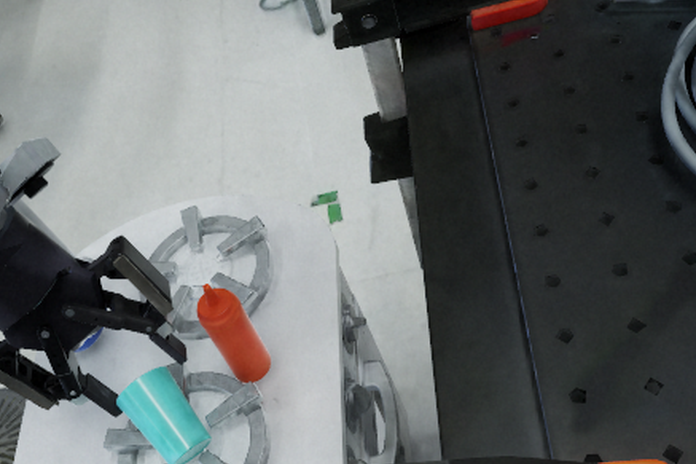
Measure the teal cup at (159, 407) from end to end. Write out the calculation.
True size ≈ 7.6 cm
Endpoints: (136, 379), (197, 455)
Size in pixels = √((197 − 136)² + (455 − 379)²) = 97 px
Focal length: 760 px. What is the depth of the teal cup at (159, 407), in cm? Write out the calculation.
Depth = focal length × true size / size in pixels = 760 × 7.6 / 97 = 59.5 cm
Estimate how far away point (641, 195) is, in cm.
31.2
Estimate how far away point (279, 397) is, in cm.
62.7
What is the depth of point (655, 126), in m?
0.33
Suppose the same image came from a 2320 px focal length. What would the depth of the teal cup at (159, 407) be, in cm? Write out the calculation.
Depth = focal length × true size / size in pixels = 2320 × 7.6 / 97 = 181.8 cm
